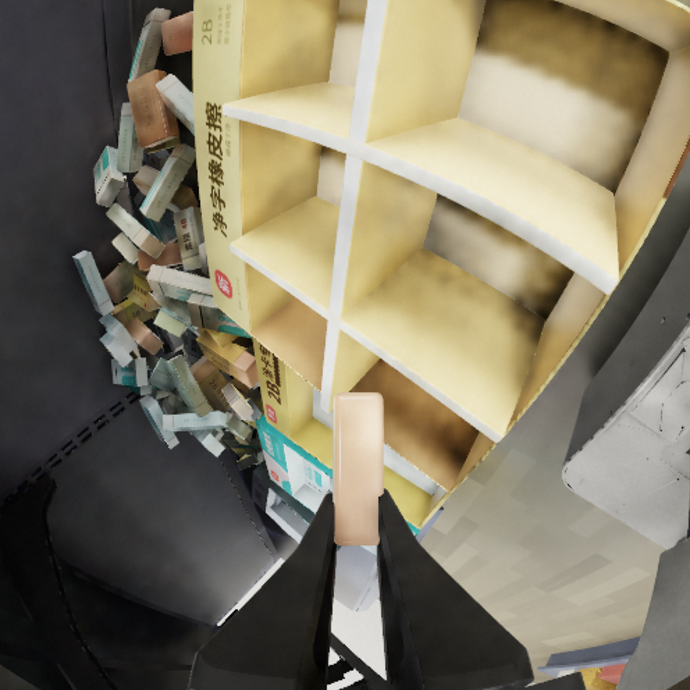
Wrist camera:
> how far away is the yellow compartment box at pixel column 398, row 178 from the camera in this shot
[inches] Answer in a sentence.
I'd estimate 4 in.
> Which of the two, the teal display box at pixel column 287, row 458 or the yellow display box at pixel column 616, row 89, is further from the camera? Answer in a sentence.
It would be the teal display box.
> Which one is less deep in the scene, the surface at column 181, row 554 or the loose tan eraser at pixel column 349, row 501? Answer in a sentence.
The loose tan eraser at pixel column 349, row 501 sits closer.
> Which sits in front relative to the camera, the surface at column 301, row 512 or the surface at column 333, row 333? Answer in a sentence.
The surface at column 333, row 333 is closer.
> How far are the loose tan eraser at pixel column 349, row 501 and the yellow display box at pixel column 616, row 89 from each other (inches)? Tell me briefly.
Just about 6 in.
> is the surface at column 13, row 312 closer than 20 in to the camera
Yep
